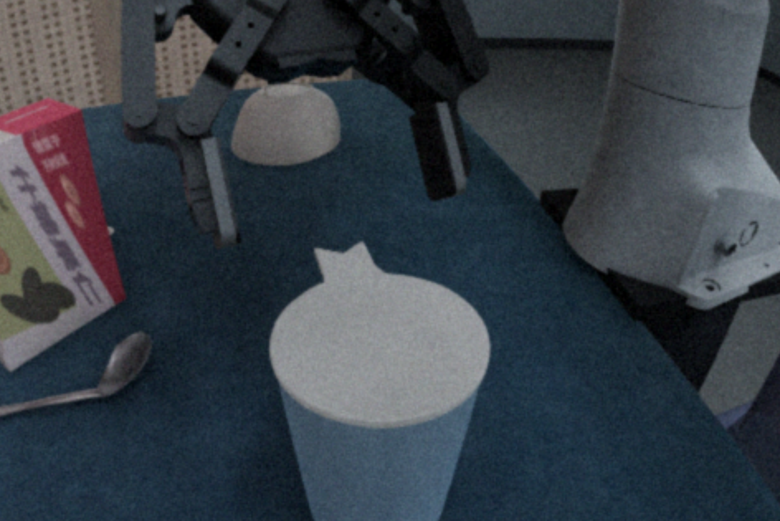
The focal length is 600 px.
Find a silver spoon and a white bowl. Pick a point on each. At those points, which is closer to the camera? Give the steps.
Silver spoon: pixel (118, 376), depth ≈ 31.8 cm
White bowl: pixel (270, 136), depth ≈ 58.0 cm
Depths: 31.8 < 58.0
Closer: silver spoon
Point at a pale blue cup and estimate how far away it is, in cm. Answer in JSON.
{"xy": [372, 506], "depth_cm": 21.7}
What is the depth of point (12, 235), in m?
0.32
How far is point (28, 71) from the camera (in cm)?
95.9
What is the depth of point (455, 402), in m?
0.19
